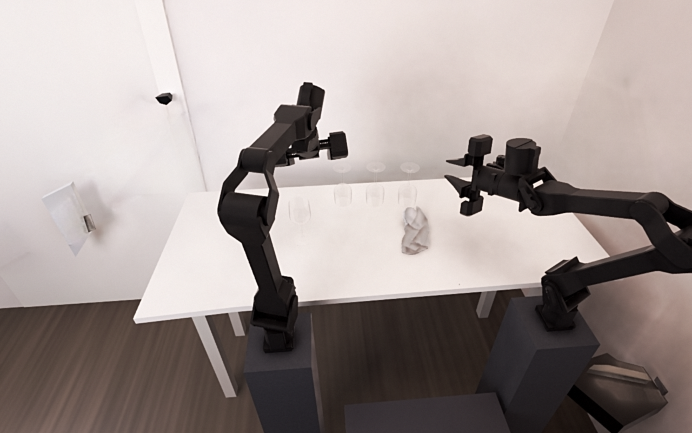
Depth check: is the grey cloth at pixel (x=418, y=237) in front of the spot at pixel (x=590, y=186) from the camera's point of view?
yes
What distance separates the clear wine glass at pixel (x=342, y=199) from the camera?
4.0 feet
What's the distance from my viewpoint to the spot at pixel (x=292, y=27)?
3.9 feet
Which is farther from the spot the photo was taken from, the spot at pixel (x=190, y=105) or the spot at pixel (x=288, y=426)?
the spot at pixel (x=190, y=105)
